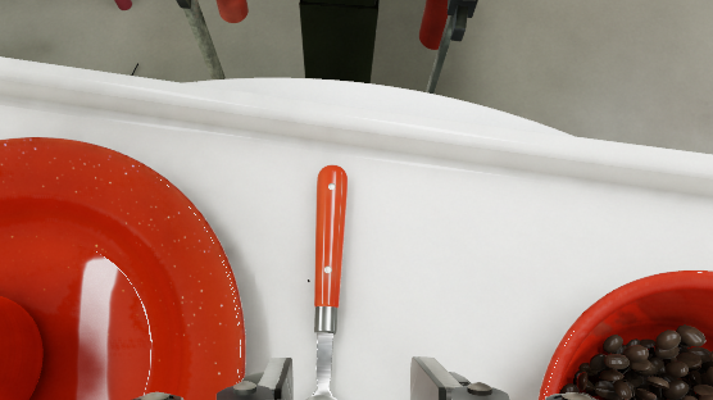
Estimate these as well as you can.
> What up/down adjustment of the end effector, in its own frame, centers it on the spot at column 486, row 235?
Up: 2.1 inches.
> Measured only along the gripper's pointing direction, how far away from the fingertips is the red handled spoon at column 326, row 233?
4.7 inches.
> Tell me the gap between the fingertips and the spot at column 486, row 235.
6.5 inches.
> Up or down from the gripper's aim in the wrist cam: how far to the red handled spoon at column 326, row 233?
Up: 2.1 inches.
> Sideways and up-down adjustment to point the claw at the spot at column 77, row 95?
Left: 6.4 inches, up: 5.5 inches.
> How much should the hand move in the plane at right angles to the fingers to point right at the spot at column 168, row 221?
Left: 3.7 inches, up: 2.4 inches.
